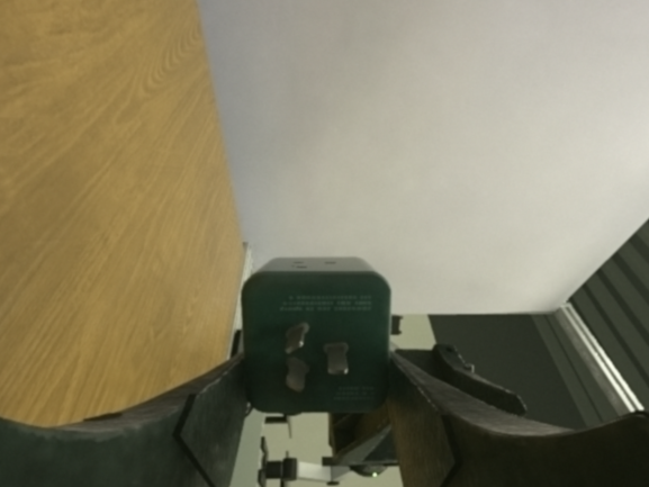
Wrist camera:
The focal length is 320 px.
Is the dark green travel adapter at (x=302, y=332) more than 0.1 metres wide, edge to edge? (Y/N)
N
